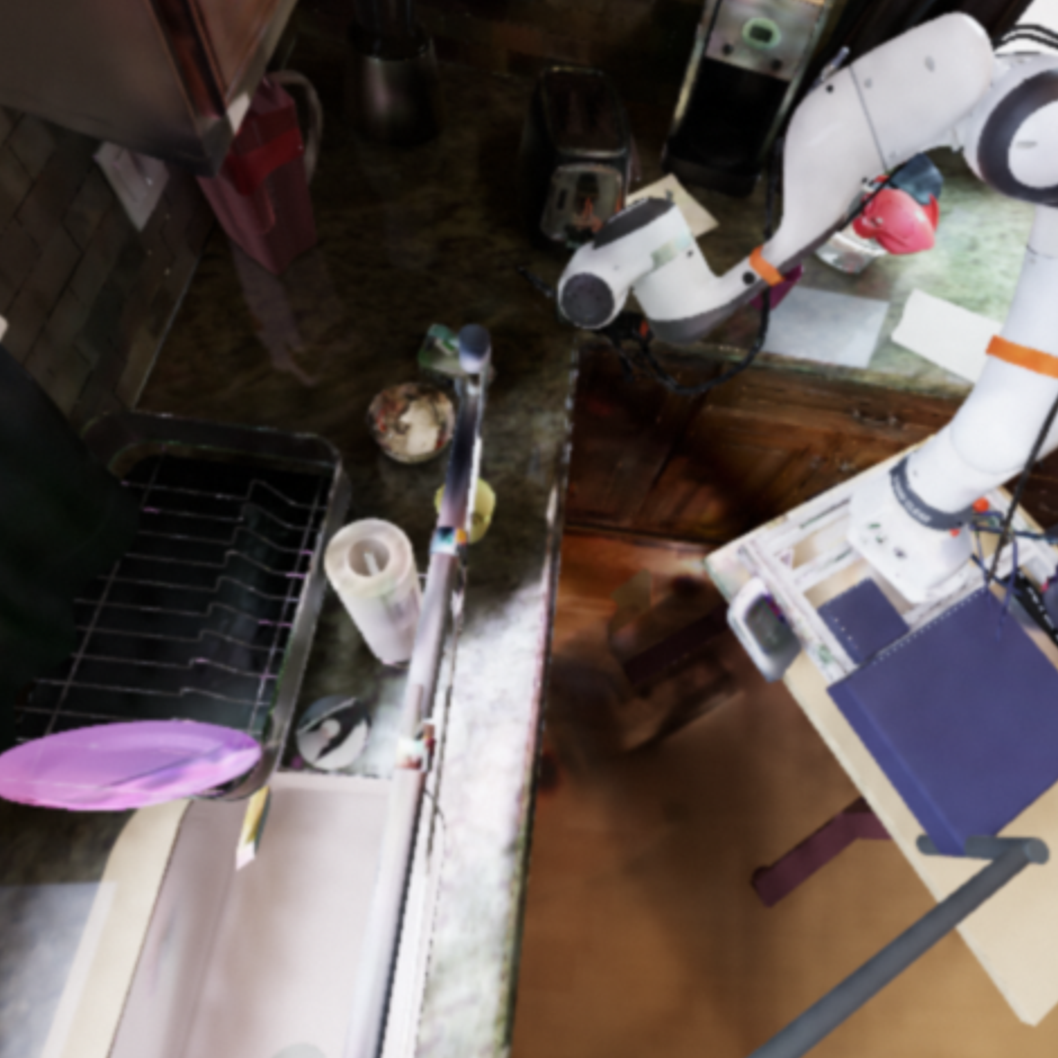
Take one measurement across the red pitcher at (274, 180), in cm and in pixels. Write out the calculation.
Physical span ≈ 23.7 cm
Edges: (236, 240), (321, 109)
Span in the image = sqrt((321 - 236)^2 + (240 - 109)^2) = 156 px
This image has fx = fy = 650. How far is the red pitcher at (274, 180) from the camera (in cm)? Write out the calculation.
Distance from the camera = focal length * physical span / span in the image = 650 * 23.7 / 156 = 98.8 cm
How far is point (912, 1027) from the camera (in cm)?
156.4
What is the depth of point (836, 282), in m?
1.24
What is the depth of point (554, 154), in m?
1.01
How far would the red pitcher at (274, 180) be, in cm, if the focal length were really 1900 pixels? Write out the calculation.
Distance from the camera = focal length * physical span / span in the image = 1900 * 23.7 / 156 = 288.7 cm
